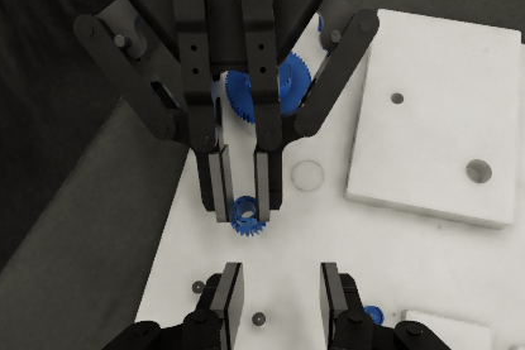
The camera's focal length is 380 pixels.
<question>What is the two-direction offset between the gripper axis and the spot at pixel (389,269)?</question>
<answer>To center the spot at pixel (389,269) on the tool axis, the gripper moves 2.6 in to the right and 1.2 in down.</answer>
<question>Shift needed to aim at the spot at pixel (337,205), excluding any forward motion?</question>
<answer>You'd go 1.4 in to the right and 0.1 in up.</answer>
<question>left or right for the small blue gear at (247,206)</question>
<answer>It's left for the small blue gear at (247,206).</answer>
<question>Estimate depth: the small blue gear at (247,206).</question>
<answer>The depth is 8.7 in.</answer>
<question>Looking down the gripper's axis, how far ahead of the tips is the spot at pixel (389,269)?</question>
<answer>2.6 in in the pointing direction.</answer>
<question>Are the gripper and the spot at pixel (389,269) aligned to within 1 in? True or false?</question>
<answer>false</answer>
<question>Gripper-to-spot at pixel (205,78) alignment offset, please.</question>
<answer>Adjust 1.3 in to the left and 3.4 in up.</answer>
